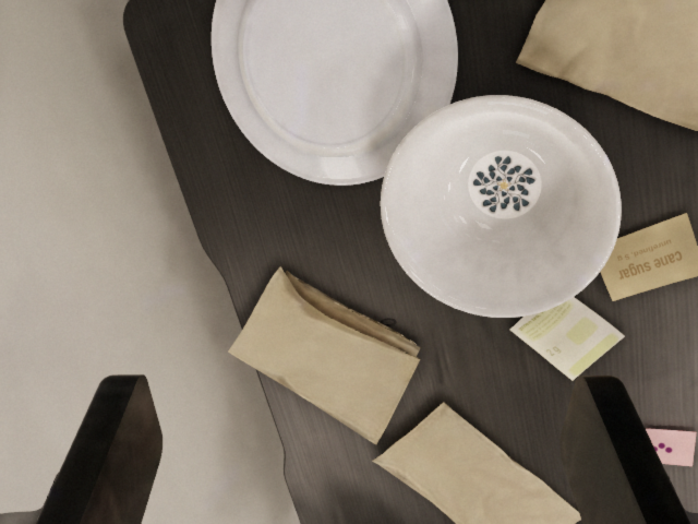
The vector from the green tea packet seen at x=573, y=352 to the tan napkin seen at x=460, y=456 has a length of 150 mm.
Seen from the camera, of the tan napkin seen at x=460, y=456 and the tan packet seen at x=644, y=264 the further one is the tan napkin.
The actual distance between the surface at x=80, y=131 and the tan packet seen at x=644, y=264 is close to 495 mm.
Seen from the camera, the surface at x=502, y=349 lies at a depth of 498 mm.
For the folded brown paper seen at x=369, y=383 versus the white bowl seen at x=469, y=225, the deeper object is the folded brown paper.
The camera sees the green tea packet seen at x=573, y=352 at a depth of 470 mm.
